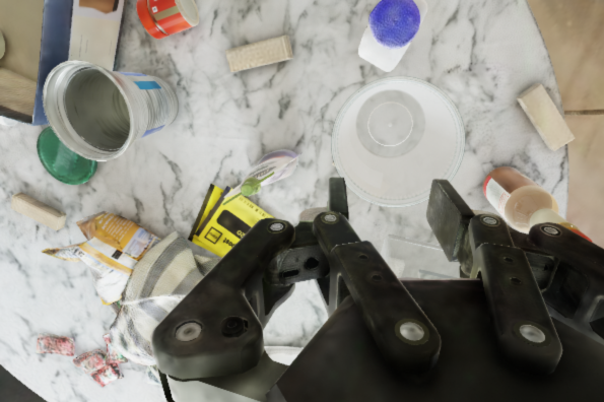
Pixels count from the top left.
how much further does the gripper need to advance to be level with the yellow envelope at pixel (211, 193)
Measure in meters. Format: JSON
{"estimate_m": 0.305}

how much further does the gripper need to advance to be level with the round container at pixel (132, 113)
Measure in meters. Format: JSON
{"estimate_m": 0.209}

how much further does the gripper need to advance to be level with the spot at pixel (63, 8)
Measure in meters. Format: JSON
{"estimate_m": 0.253}

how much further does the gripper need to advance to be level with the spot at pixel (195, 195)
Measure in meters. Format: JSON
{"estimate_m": 0.310}

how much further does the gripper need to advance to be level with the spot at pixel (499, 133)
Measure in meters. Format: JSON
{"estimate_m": 0.265}

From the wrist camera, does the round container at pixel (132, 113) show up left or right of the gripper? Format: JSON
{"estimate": "left"}

